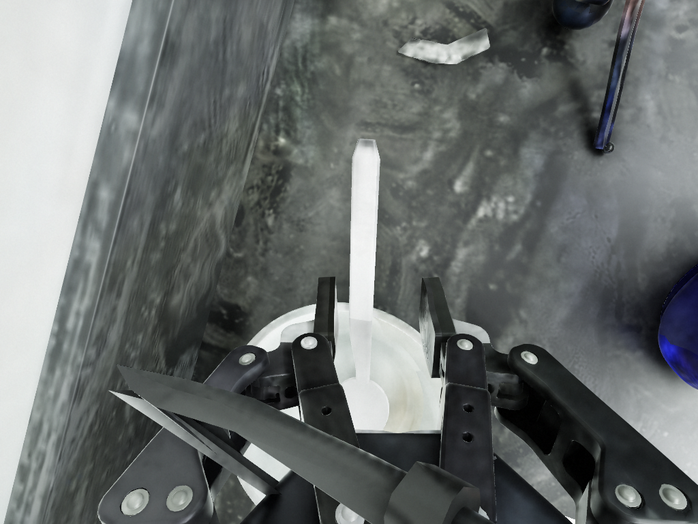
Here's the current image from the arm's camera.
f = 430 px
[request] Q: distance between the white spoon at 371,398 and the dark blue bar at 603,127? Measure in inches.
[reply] roughly 7.3 inches
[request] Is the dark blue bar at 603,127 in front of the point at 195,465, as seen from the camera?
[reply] No
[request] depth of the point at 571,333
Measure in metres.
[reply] The depth is 0.234 metres.
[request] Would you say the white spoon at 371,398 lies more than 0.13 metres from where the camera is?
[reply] Yes
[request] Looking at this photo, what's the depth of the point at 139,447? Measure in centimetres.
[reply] Depth: 23.5 centimetres.
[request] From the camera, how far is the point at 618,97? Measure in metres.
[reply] Close to 0.212 metres.
